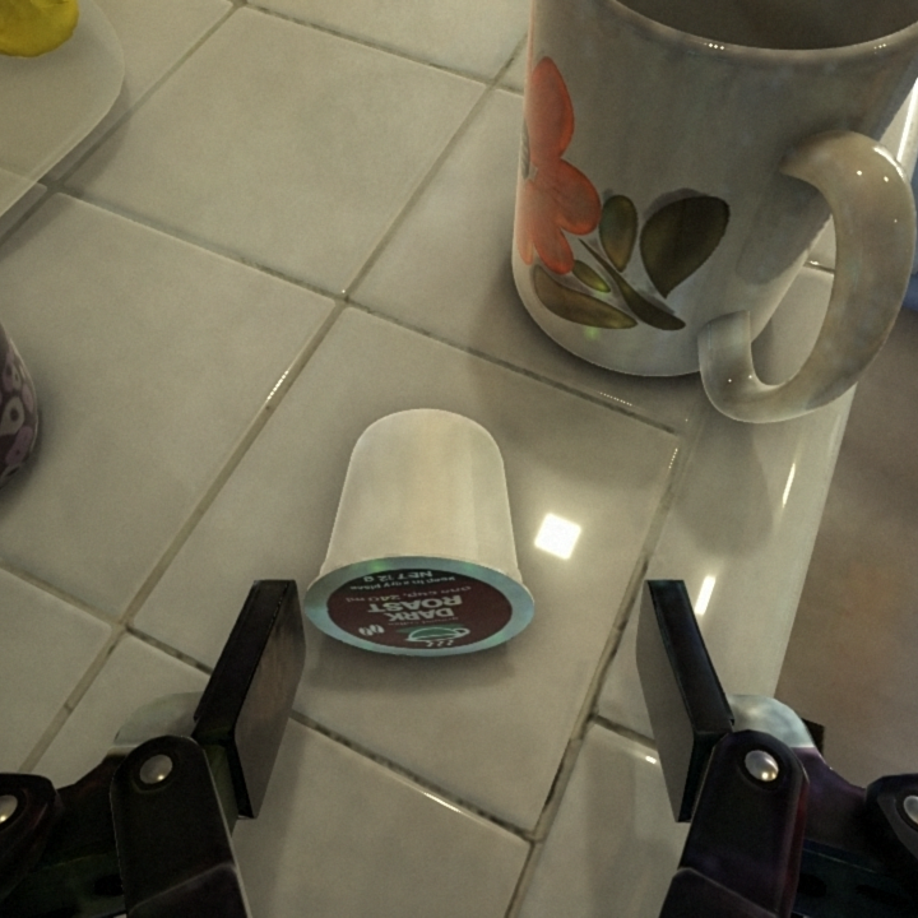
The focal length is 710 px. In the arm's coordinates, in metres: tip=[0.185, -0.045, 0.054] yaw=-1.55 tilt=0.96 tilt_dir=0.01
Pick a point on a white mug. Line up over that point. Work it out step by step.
White mug: pixel (699, 251)
Spot straight below the gripper: (468, 624)
Gap right in the image ≈ 0.052 m
Gap up in the image ≈ 0.072 m
Image right, in the arm's axes = (cos(yaw), sin(yaw)) = (cos(-1.55), sin(-1.55)) = (0.021, -1.000)
Image up, in the arm's axes = (-sin(yaw), cos(yaw)) = (1.000, 0.021)
Move = gap right · image right + gap up · image up = 0.052 · (0.021, -1.000) + 0.072 · (1.000, 0.021) = (0.073, -0.050) m
Goal = tip + move = (0.185, -0.045) + (0.073, -0.050) = (0.258, -0.095) m
Distance to move = √(0.073² + (-0.050)²) = 0.088 m
Lined up before moving (within 0.02 m)? 0.088 ≥ 0.02, so no
